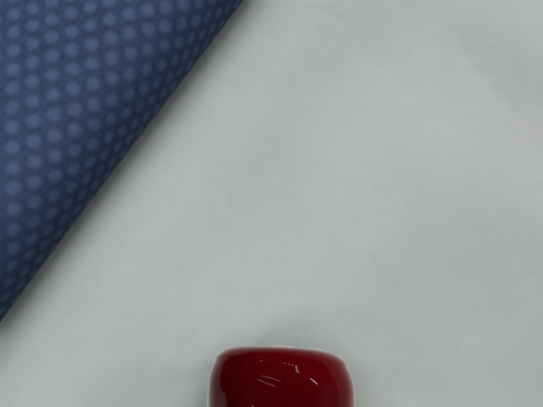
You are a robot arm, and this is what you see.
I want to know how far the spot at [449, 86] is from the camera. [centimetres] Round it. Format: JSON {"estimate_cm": 20}
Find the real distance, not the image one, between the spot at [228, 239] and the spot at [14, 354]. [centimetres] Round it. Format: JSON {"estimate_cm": 7}
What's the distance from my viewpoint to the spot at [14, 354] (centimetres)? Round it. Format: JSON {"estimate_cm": 18}
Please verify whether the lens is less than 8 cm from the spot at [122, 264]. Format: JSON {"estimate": false}
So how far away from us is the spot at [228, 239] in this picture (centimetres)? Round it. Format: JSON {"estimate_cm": 18}
